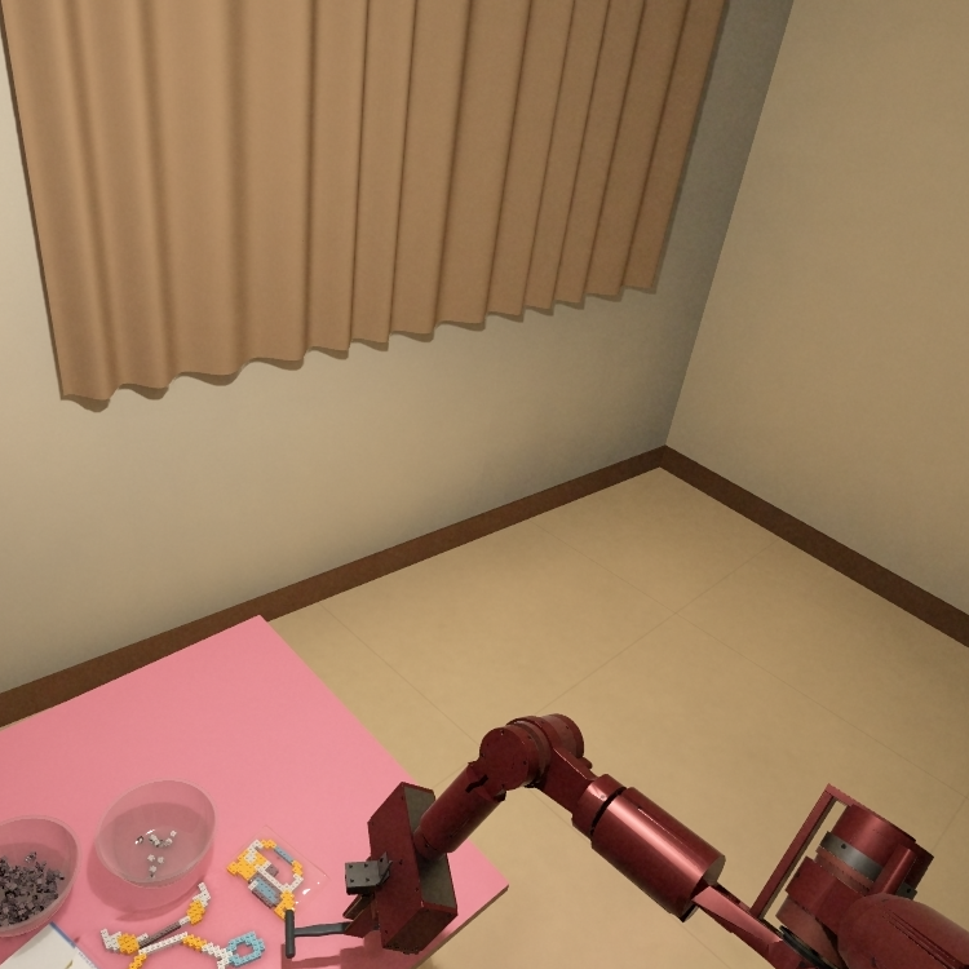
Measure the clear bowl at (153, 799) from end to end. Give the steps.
Actual span ≈ 13.7 cm
Opposite edges: (121, 878), (192, 781)
Span in pixels = sqrt((192 - 121)^2 + (878 - 781)^2) = 120 px
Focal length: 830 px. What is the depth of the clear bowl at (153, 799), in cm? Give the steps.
Depth = focal length * actual span / span in pixels = 830 * 13.7 / 120 = 94.8 cm
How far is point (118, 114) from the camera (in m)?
1.344
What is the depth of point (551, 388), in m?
2.503
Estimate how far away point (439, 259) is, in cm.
188.3
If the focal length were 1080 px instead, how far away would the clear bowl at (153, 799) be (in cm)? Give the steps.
Depth = focal length * actual span / span in pixels = 1080 * 13.7 / 120 = 123.3 cm
